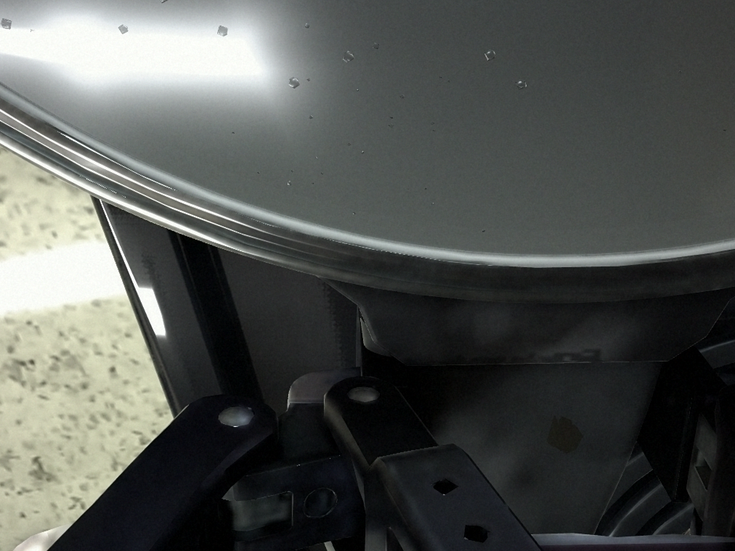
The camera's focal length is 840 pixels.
Input: Hey, which is nearer the camera, the spot at (580, 356) or the spot at (83, 309)?
Output: the spot at (580, 356)
Input: Can you tell how far the spot at (50, 150) is from the camera?
Output: around 11.1 centimeters
Input: the depth at the spot at (654, 279)?
Output: around 12.3 centimeters
Input: How far does the camera sit from the spot at (710, 519)?
Output: around 11.7 centimeters
Input: distance from camera to the spot at (594, 292)?
Output: around 12.3 centimeters
